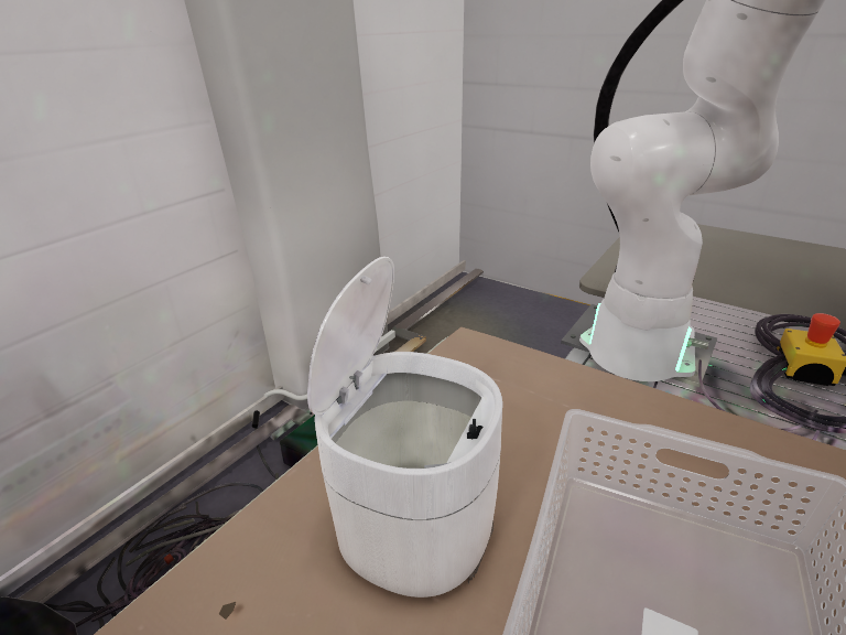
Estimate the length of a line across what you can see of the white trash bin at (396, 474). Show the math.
Physical size ≈ 25.5 cm
Opposite edges: (375, 259), (444, 592)
Size in the image = √((444 − 375)² + (592 − 259)²) = 340 px
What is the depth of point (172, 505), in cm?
153.4
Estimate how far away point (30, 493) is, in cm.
133.9
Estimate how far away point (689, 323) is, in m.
0.788
